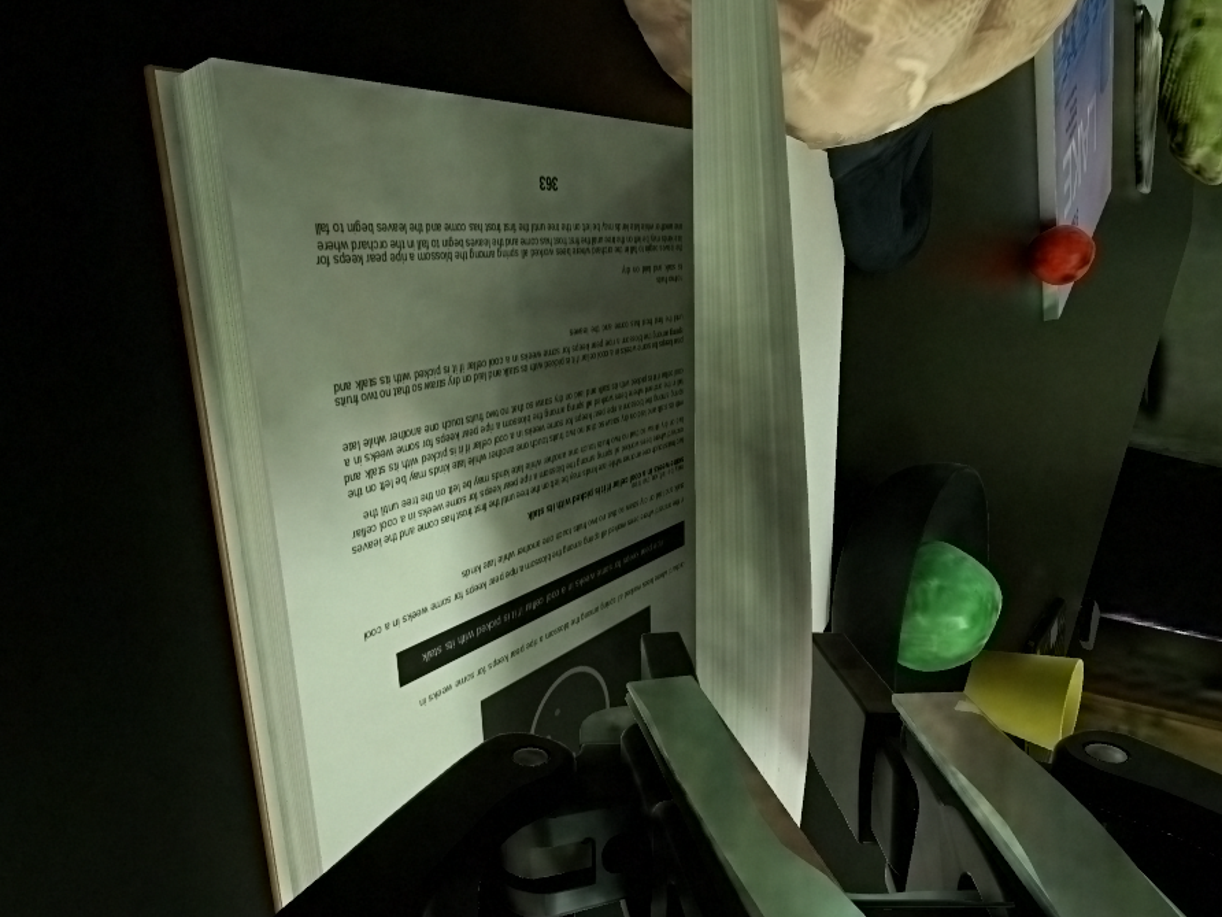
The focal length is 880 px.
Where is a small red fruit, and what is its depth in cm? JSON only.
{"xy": [1061, 261], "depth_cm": 69.7}
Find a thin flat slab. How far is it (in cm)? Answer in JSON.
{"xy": [1150, 36], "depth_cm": 94.1}
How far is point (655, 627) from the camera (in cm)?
30.6
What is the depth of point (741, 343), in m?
0.128
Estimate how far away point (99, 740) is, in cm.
18.8
